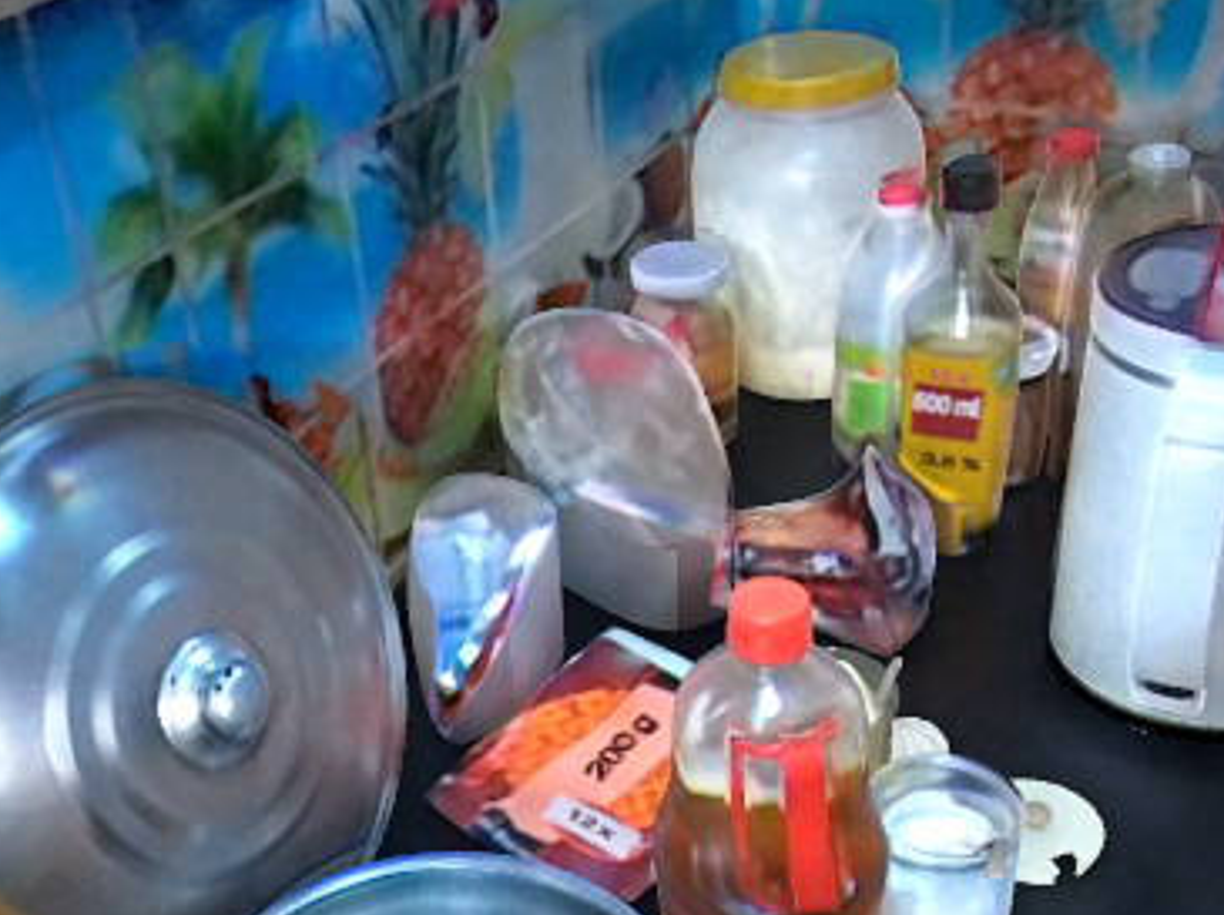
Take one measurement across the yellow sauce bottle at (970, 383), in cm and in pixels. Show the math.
Physical span ≈ 7.8 cm
Edge pixels: (895, 377), (1019, 387)
Apparent span = sqrt((1019 - 895)^2 + (387 - 377)^2) = 124 px
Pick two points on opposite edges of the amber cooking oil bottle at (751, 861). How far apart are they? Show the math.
Physical span ≈ 10.5 cm
Edge pixels: (654, 861), (888, 861)
Apparent span = 888 - 654 = 234 px
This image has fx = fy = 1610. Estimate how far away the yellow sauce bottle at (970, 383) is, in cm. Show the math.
Distance = focal length * physical span / apparent span = 1610 * 7.8 / 124 = 101.3 cm
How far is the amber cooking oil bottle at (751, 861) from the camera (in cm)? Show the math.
Distance = focal length * physical span / apparent span = 1610 * 10.5 / 234 = 72.2 cm
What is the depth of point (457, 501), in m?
1.02
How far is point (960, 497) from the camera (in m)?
1.08
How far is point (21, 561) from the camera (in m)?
0.76
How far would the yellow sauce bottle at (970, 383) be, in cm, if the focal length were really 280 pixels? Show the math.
Distance = focal length * physical span / apparent span = 280 * 7.8 / 124 = 17.6 cm
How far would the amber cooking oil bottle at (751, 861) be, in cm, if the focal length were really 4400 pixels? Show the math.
Distance = focal length * physical span / apparent span = 4400 * 10.5 / 234 = 197.4 cm
